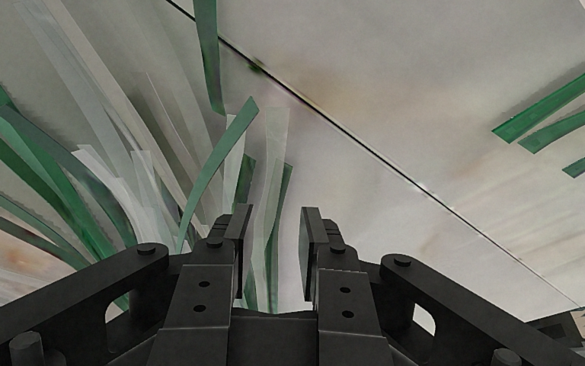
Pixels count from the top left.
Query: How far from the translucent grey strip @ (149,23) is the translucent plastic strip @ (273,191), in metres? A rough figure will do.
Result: about 0.10 meters
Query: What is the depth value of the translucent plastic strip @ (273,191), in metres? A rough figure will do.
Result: about 0.20 meters
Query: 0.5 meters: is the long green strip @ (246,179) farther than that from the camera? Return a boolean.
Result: false
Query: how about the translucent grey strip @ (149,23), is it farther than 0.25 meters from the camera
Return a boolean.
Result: false
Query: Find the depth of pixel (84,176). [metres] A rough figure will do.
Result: about 0.21 meters
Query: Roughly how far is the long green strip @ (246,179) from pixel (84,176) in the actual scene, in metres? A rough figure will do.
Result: about 0.09 meters
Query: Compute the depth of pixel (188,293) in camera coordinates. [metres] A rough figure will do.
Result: about 0.08 meters
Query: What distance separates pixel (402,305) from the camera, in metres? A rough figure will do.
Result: about 0.11 meters
